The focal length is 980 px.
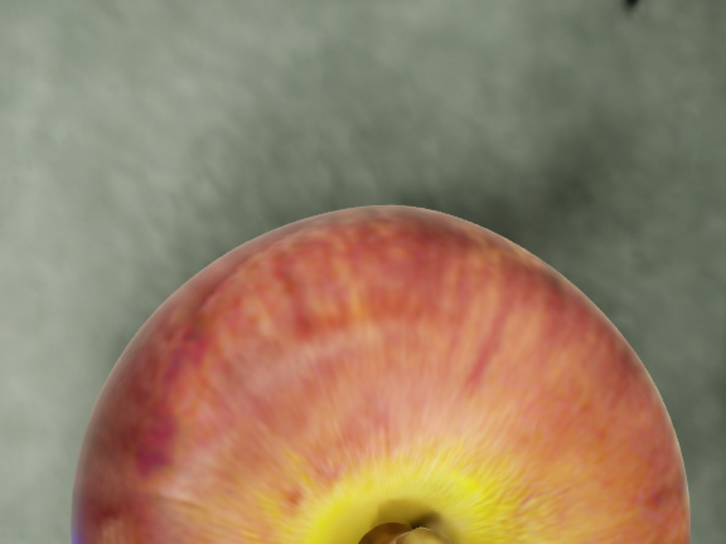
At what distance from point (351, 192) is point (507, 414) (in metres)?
0.073

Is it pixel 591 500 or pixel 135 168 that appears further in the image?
pixel 135 168

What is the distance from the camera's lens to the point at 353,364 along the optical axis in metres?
0.092

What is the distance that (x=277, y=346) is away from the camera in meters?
0.091

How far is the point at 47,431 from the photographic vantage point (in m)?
0.154

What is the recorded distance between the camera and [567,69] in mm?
164

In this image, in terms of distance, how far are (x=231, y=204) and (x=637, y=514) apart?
86mm

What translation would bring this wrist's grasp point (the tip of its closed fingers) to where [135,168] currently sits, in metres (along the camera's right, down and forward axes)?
(-0.039, -0.050, 0.050)

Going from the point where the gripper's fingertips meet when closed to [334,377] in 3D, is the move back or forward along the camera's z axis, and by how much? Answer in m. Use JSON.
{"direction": "back", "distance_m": 0.017}

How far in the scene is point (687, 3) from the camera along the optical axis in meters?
0.166

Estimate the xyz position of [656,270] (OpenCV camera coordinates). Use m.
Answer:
(0.048, 0.000, 0.161)

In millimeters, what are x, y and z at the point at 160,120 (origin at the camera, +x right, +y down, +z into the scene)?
(-33, -25, 160)

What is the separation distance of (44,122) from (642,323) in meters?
0.103

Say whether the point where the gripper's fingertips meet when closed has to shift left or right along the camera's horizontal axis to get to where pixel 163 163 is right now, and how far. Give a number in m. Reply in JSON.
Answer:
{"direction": "left", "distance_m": 0.034}

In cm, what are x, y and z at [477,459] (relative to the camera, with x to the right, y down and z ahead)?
(1.1, 1.8, 9.5)

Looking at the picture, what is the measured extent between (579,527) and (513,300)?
23 mm

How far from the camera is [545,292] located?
0.099m

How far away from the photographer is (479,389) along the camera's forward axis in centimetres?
9.4

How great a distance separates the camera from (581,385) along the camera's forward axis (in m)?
0.095

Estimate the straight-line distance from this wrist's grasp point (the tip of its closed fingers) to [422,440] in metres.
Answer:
0.022

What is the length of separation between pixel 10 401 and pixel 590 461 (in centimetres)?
9.8

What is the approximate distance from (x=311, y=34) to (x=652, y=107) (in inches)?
2.26

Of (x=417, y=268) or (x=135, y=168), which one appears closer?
(x=417, y=268)

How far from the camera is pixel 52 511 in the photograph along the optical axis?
0.503 feet
